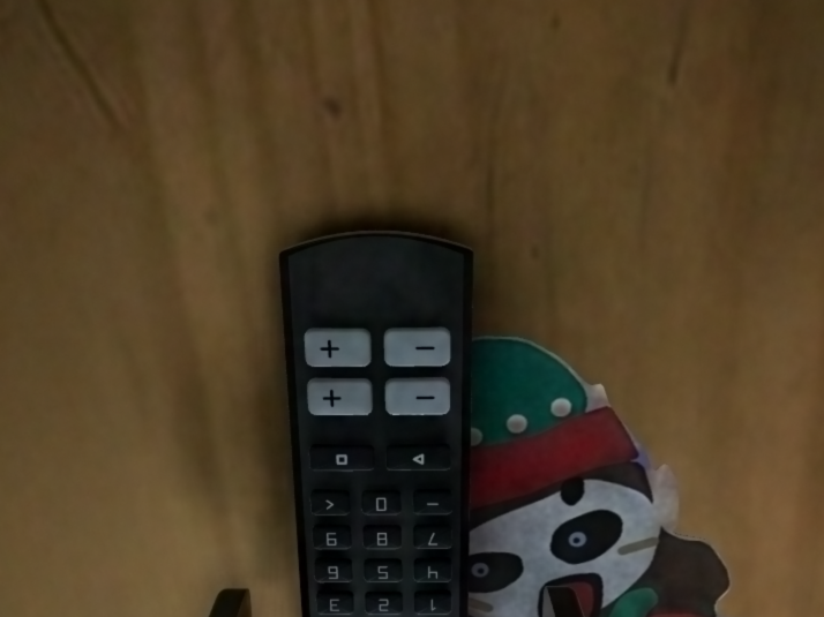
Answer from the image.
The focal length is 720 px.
Q1. To get the tool pointing straight at the surface at column 808, row 542, which way do I go and by how much? Report lengths in mm.
A1. right by 95 mm / up by 13 mm

Q2. Along the gripper's forward direction, how far do the fingertips have left to the surface at column 76, row 258? Report lengths in mm.
A2. 5 mm

Q3. What is the forward (approach-axis) distance from the jaw tips to the surface at column 808, row 542? Report lengths in mm.
A3. 6 mm

Q4. Please state the horizontal and vertical adjustment that aligns the gripper's axis with the surface at column 76, row 258. Report lengths in mm.
A4. left by 65 mm / up by 80 mm

